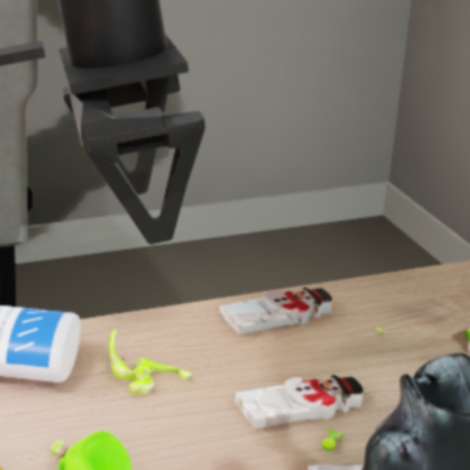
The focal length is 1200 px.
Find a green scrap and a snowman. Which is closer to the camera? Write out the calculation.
Green scrap: at (144, 387), depth ≈ 77.1 cm
Snowman: at (247, 315), depth ≈ 85.2 cm
Comparison: 77.1 < 85.2
Closer to the camera: green scrap
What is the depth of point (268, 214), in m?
2.70
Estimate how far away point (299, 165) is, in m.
2.69
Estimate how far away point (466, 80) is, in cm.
245.1
